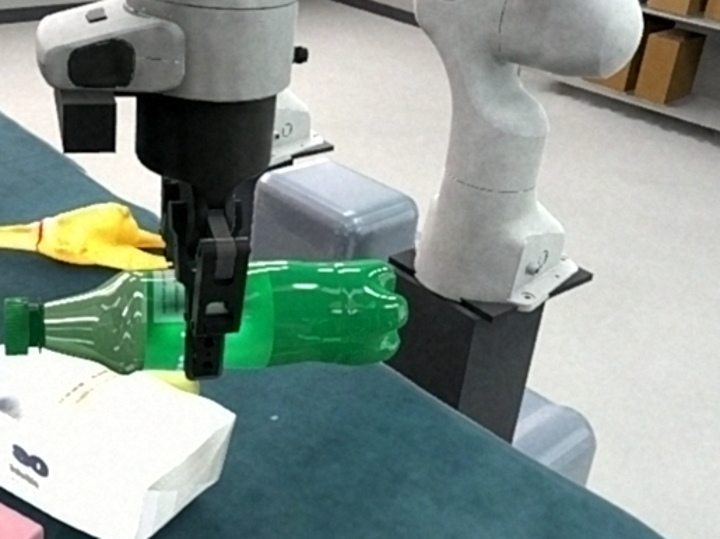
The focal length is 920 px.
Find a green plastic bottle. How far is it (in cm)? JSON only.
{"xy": [308, 306], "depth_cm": 54.5}
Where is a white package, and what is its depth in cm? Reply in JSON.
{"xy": [97, 481], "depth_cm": 65.7}
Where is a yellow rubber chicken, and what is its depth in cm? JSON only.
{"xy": [62, 240], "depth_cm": 107.6}
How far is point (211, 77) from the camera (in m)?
0.446
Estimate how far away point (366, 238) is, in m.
1.234
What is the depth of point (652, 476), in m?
1.992
